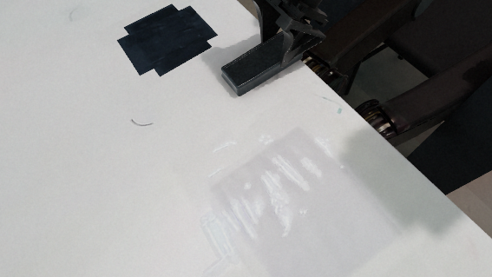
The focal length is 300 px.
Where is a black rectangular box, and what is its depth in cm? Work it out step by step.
Position in the image: (265, 61)
Endpoints: (252, 48), (270, 78)
Apparent size = sqrt((270 - 252)^2 + (78 - 48)^2) = 35 px
Actual size ≈ 5.5 cm
Depth = focal length * actual size / apparent size = 300 * 5.5 / 35 = 47.1 cm
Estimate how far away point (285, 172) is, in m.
0.40
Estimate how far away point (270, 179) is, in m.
0.39
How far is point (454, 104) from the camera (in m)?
0.66
